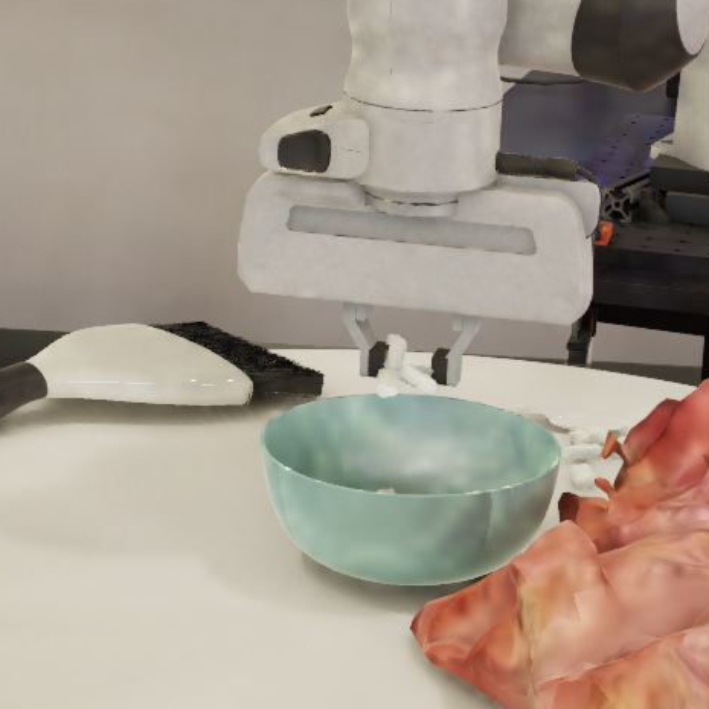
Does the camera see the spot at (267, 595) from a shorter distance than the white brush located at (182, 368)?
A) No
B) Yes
B
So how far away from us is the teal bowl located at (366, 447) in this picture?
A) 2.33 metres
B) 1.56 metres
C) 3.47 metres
B
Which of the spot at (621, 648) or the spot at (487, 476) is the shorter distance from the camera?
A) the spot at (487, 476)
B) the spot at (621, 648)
B
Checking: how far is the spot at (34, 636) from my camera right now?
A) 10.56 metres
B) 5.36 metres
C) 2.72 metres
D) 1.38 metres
D
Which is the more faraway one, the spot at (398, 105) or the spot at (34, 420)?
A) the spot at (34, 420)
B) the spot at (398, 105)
A
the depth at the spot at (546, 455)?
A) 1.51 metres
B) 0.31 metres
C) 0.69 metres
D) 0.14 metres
A
